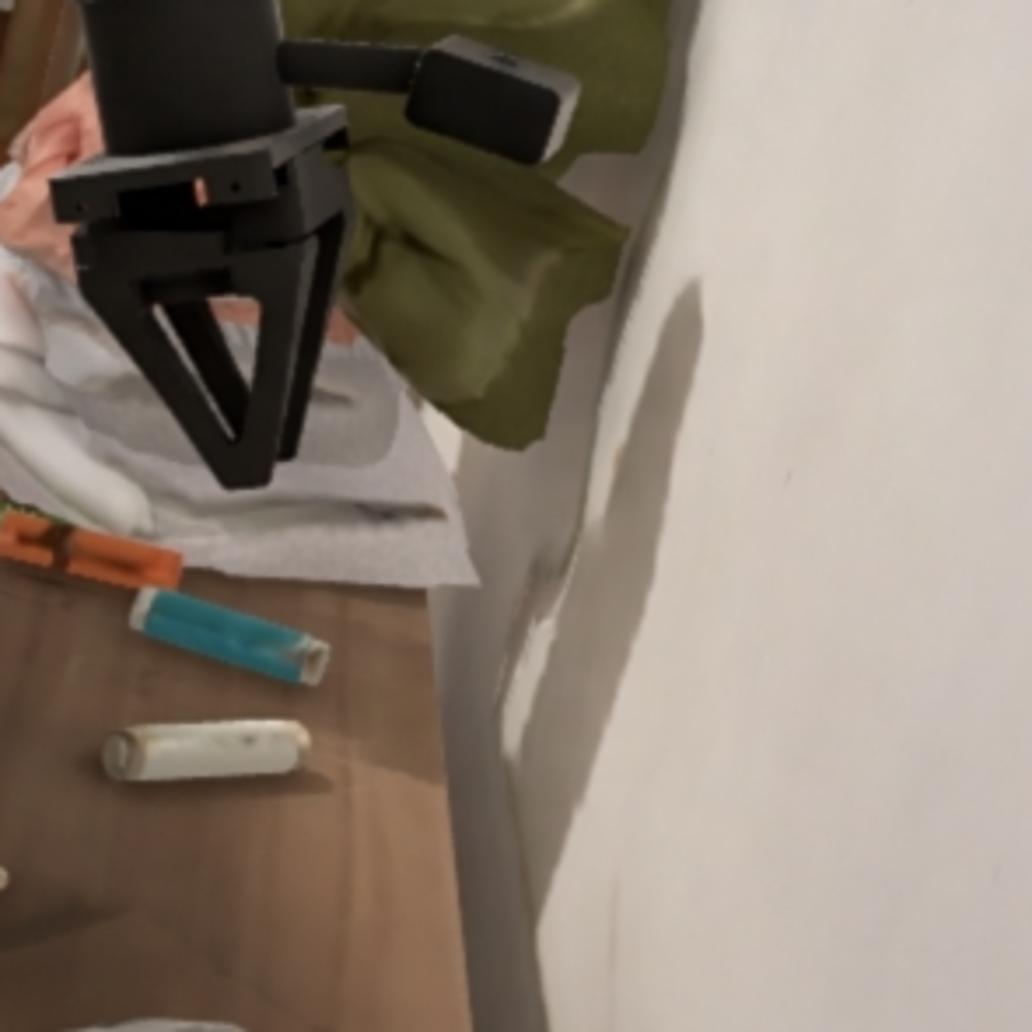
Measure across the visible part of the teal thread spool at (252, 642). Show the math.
True span ≈ 6.1 cm
Edges: (133, 604), (324, 666)
Span in the image = sqrt((324 - 133)^2 + (666 - 604)^2) = 201 px
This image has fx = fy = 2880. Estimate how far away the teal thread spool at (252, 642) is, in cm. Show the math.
Depth = focal length * true span / span in the image = 2880 * 6.1 / 201 = 87.4 cm
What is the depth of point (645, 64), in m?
0.929
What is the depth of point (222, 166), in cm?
78.8
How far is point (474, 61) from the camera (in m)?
0.802
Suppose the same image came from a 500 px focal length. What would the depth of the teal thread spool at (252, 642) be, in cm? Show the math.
Depth = focal length * true span / span in the image = 500 * 6.1 / 201 = 15.2 cm
